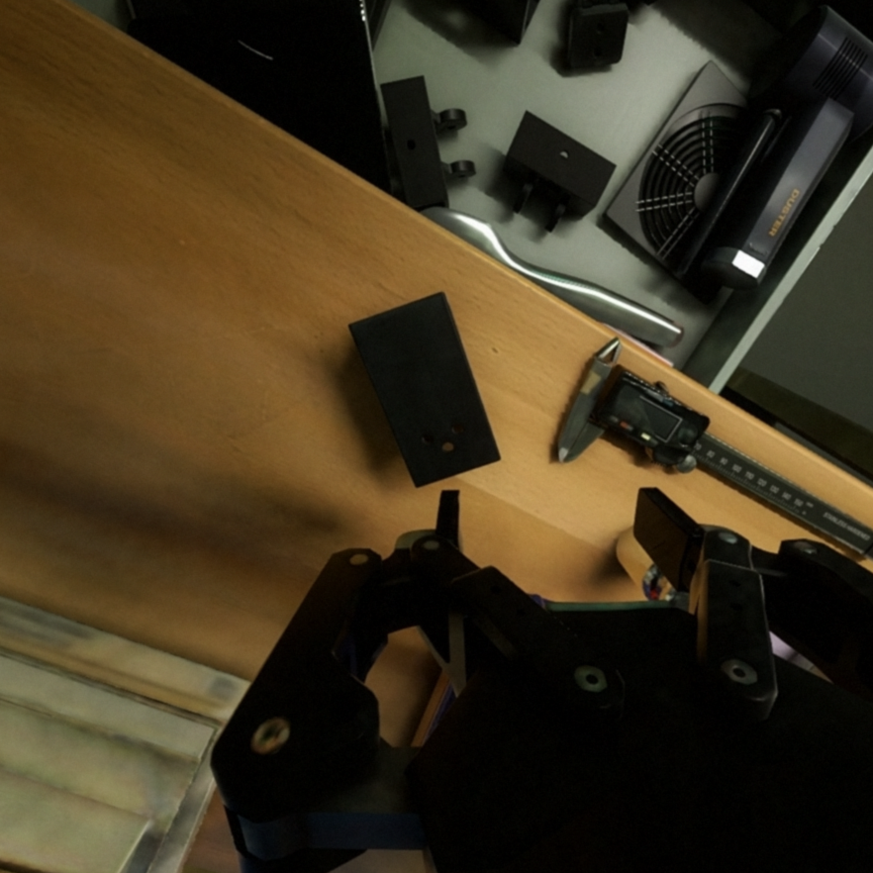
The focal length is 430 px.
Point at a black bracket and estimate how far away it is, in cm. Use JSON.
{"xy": [538, 145], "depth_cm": 30.7}
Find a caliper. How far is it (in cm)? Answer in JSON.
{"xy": [655, 413], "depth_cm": 23.5}
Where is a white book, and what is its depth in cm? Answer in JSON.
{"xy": [100, 756], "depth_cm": 22.9}
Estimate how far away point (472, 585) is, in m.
0.092
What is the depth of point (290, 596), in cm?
27.3
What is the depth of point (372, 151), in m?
0.304
